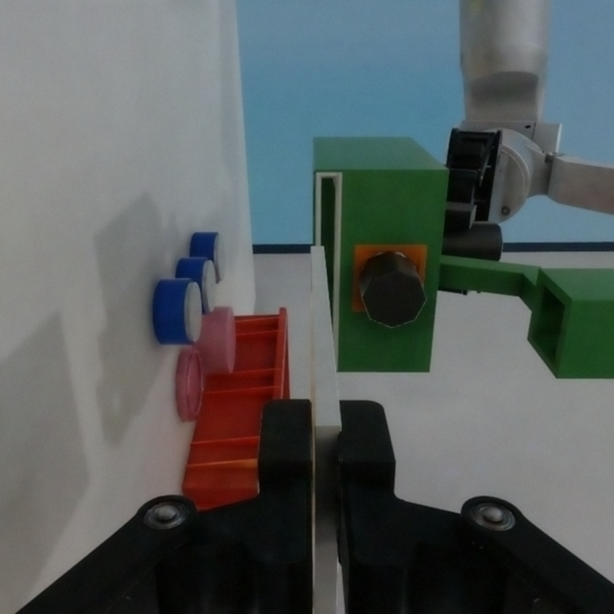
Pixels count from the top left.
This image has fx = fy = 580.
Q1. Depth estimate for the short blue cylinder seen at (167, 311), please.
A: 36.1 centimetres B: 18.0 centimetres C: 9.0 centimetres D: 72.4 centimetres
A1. A

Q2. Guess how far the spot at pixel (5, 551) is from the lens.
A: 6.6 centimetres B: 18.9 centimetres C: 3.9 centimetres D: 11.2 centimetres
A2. B

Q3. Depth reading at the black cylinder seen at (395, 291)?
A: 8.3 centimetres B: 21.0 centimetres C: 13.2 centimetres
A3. B

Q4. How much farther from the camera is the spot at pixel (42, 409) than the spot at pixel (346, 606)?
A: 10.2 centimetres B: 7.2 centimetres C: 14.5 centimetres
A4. C

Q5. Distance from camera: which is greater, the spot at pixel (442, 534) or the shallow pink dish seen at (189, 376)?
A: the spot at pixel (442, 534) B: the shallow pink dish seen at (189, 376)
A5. B

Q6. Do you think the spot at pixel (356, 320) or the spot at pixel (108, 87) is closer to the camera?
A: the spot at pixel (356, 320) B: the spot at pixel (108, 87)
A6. A

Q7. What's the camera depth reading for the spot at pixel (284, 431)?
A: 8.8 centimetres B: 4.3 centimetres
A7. A

